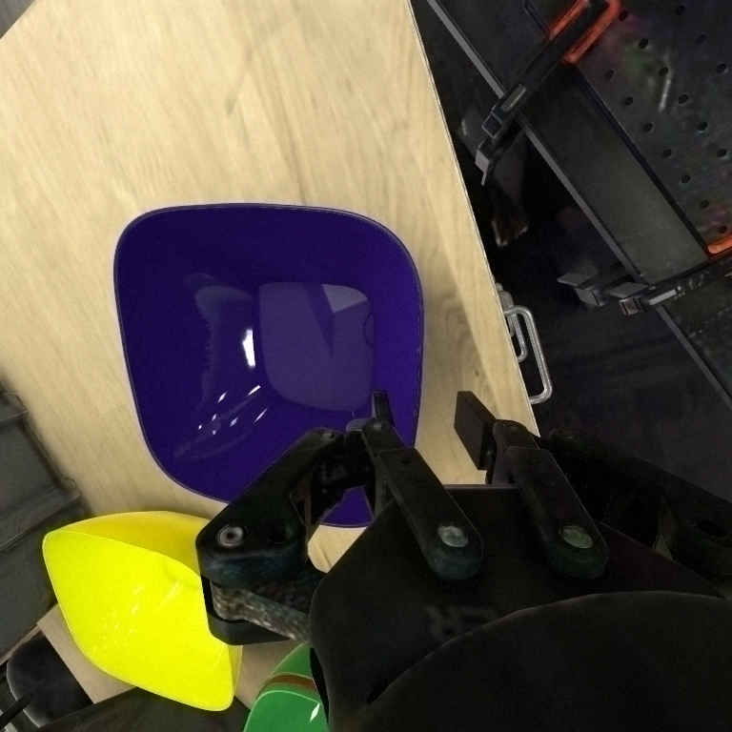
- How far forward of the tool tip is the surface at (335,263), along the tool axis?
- 8.4 centimetres
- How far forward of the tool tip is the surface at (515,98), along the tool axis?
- 14.4 centimetres
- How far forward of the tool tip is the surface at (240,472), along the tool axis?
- 7.2 centimetres
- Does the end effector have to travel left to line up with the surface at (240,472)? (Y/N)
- Y
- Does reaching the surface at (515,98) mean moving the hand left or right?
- right
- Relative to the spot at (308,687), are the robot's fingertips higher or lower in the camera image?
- higher
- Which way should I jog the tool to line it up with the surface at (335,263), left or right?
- left
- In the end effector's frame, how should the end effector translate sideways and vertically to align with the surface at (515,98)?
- 9.1 centimetres to the right, 18.6 centimetres up
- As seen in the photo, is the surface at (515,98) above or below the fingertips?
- above
